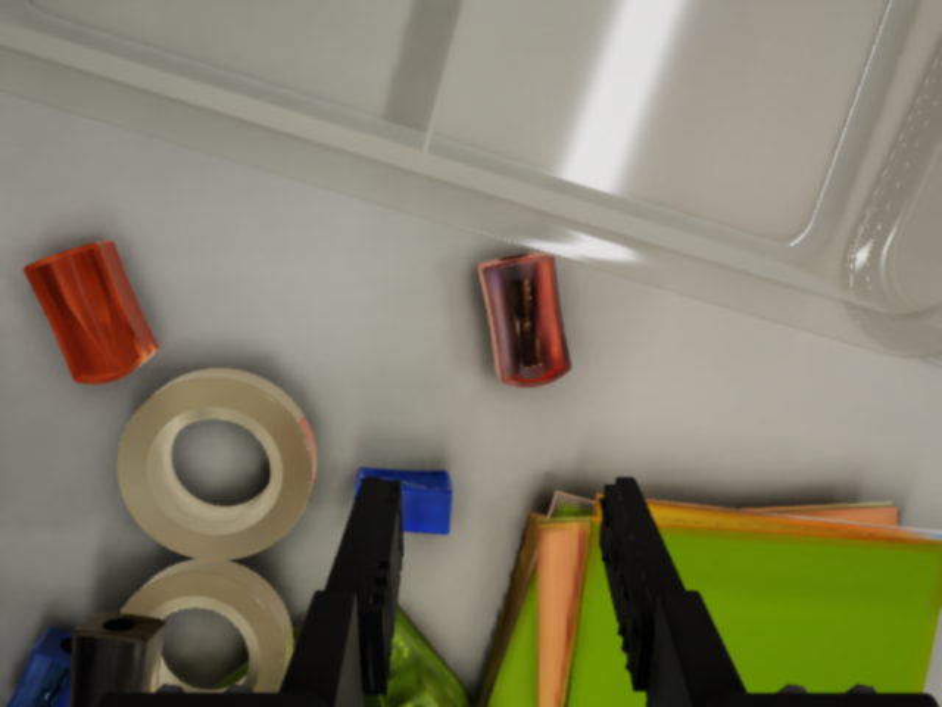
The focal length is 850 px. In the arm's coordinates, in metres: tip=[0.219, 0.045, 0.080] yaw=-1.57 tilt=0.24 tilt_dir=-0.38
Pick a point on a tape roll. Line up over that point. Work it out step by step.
Tape roll: at (187, 538)
Going straight down, the gripper lands at: (464, 411)
Error right in the image ~ -0.074 m
Error up in the image ~ -0.029 m
Image right, in the arm's axes = (cos(yaw), sin(yaw)) = (cos(-1.57), sin(-1.57)) = (0.001, -1.000)
Image up, in the arm's axes = (-sin(yaw), cos(yaw)) = (1.000, 0.001)
Move = error right * image right + error up * image up = -0.074 * (0.001, -1.000) + (-0.029) * (1.000, 0.001) = (-0.029, 0.074) m
Target = tip + move = (0.219, 0.045) + (-0.029, 0.074) = (0.190, 0.119) m
Length of the move = sqrt((-0.029)**2 + 0.074**2) = 0.079 m
Lined up to begin with (within 0.02 m)? 0.079 >= 0.02, so no
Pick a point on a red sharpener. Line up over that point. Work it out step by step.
Red sharpener: at (69, 301)
Going straight down, the gripper lands at: (464, 411)
Error right in the image ~ -0.099 m
Error up in the image ~ 0.033 m
Image right, in the arm's axes = (cos(yaw), sin(yaw)) = (cos(-1.57), sin(-1.57)) = (0.001, -1.000)
Image up, in the arm's axes = (-sin(yaw), cos(yaw)) = (1.000, 0.001)
Move = error right * image right + error up * image up = -0.099 * (0.001, -1.000) + 0.033 * (1.000, 0.001) = (0.033, 0.099) m
Target = tip + move = (0.219, 0.045) + (0.033, 0.099) = (0.252, 0.144) m
Length of the move = sqrt(0.033**2 + 0.099**2) = 0.104 m
Lined up to begin with (within 0.02 m)? 0.104 >= 0.02, so no
